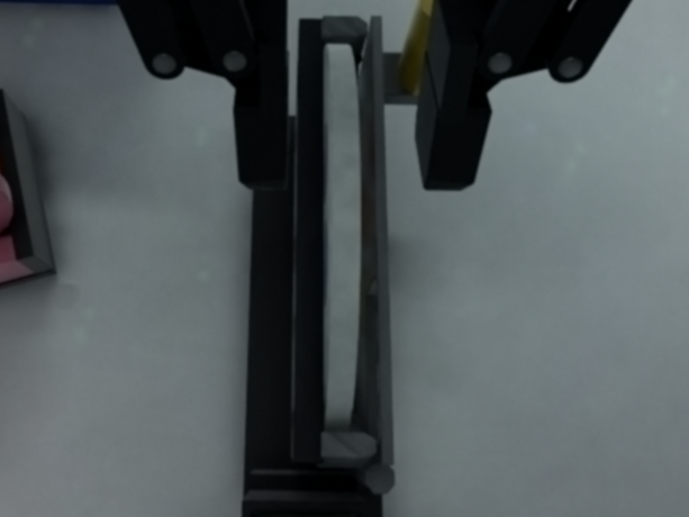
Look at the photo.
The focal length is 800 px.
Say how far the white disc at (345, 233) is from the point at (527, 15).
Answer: 0.069 meters
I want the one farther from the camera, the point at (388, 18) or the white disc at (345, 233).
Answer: the point at (388, 18)
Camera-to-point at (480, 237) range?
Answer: 0.292 meters
